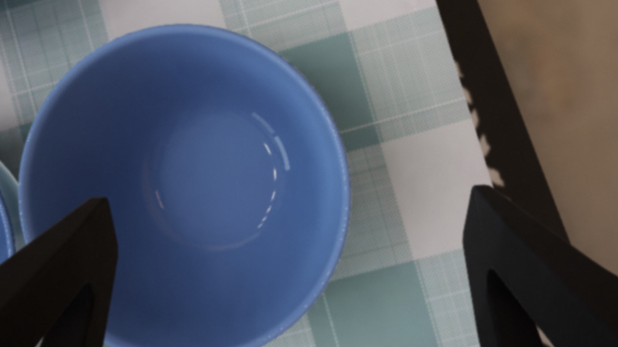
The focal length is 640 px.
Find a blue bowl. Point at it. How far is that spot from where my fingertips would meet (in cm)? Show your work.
Where the fingertips would meet: at (290, 218), depth: about 11.6 cm
Blue bowl: at (246, 162), depth: about 39.6 cm
Forward = object depth - fingertip depth = 39.6 - 11.6 = 28.0 cm
Right of the fingertips: about -4.1 cm
Down from the fingertips: about 1.9 cm
Distance = sqrt(forward^2 + right^2 + down^2) = sqrt(28.0^2 + (-4.1)^2 + 1.9^2) = 28.4 cm
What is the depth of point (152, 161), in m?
0.40
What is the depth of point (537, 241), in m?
0.09
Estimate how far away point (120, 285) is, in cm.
35.1
